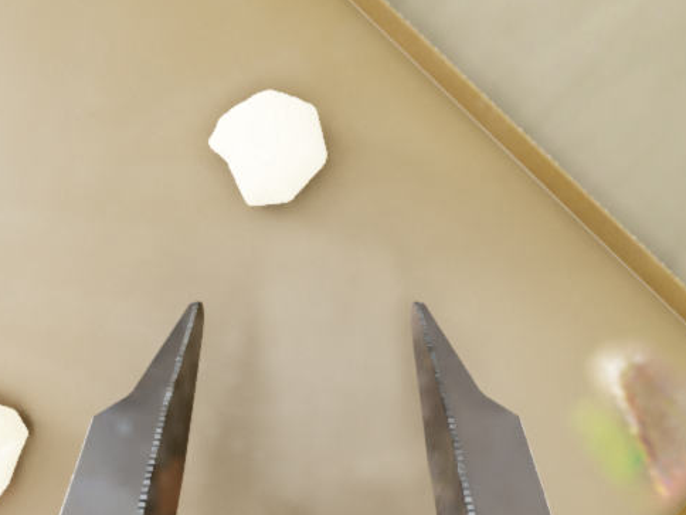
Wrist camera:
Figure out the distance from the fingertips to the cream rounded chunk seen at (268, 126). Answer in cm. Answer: 7.3 cm
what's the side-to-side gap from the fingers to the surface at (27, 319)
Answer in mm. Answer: left by 105 mm
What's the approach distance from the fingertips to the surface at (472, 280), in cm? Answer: 4.7 cm
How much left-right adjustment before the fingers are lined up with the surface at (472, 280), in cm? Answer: right by 6.1 cm
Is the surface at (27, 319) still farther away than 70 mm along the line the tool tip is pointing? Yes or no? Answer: no
